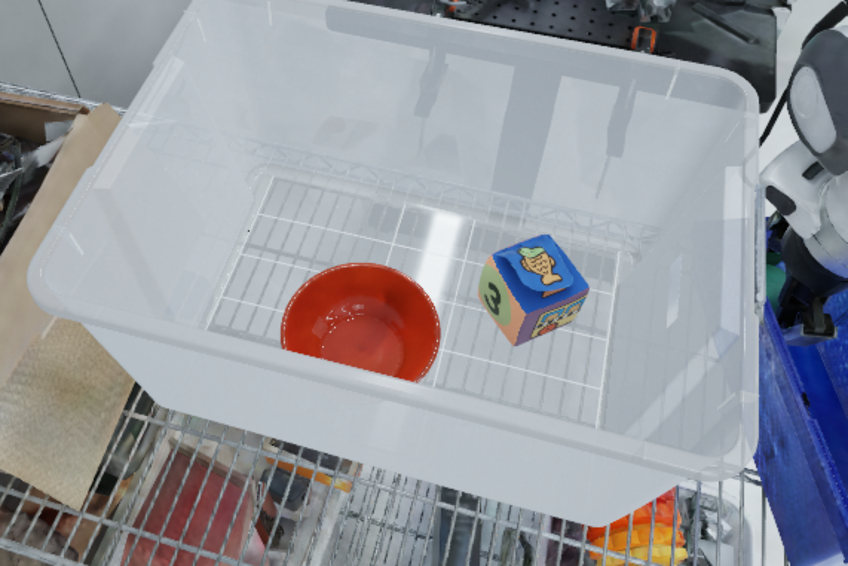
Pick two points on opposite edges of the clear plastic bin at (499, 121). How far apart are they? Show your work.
Actual span ≈ 55.2 cm
Opposite edges: (73, 190), (763, 316)
Span in pixels = √((763 - 73)² + (316 - 190)²) = 701 px
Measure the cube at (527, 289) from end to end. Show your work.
Actual span ≈ 10.4 cm
Opposite edges: (490, 315), (571, 261)
Span in pixels = √((571 - 490)² + (315 - 261)²) = 97 px
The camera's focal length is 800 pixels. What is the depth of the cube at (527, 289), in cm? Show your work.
Distance from the camera = focal length × actual span / span in pixels = 800 × 10.4 / 97 = 85.8 cm
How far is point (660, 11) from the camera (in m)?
1.054
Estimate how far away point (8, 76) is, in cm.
154.5
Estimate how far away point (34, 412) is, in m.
0.689
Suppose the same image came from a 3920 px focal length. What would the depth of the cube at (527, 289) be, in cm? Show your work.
Distance from the camera = focal length × actual span / span in pixels = 3920 × 10.4 / 97 = 420.3 cm
